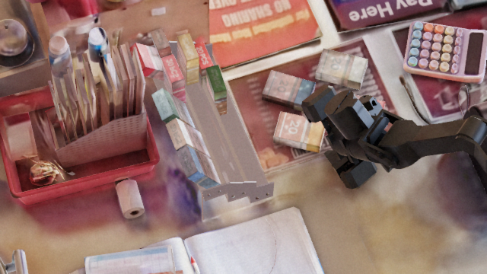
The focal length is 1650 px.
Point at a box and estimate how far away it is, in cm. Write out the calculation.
Location: (342, 69)
Edges: (318, 63), (364, 74)
Apparent size = sqrt((364 - 318)**2 + (74 - 63)**2) = 47 px
True size ~ 8.5 cm
Depth = focal length * true size / apparent size = 1650 * 8.5 / 47 = 298.4 cm
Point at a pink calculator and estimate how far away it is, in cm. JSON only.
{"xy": [434, 52], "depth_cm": 303.2}
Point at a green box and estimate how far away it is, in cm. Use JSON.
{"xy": [220, 97], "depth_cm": 291.6}
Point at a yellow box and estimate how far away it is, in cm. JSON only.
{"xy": [184, 52], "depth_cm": 291.2}
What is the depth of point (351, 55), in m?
3.03
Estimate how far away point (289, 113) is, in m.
2.96
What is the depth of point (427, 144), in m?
2.62
